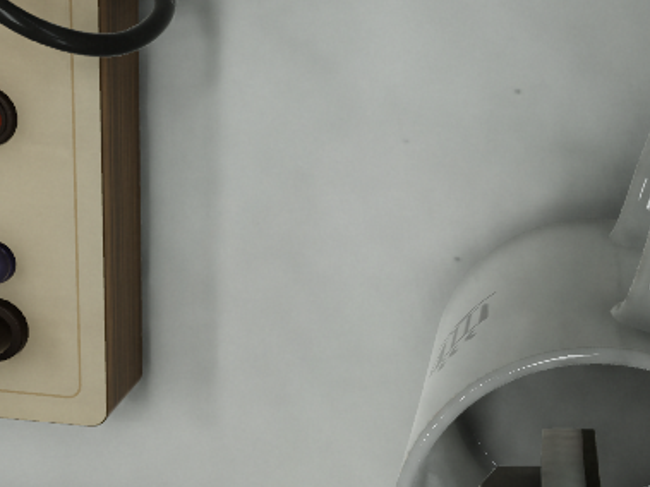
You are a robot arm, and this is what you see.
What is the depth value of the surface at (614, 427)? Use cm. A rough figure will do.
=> 33 cm
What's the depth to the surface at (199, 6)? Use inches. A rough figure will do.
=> 13 in
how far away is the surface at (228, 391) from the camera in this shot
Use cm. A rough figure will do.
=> 36 cm
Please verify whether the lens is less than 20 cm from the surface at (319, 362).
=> no
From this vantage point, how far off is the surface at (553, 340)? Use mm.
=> 244 mm
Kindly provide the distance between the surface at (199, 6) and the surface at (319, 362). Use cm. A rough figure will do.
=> 10 cm
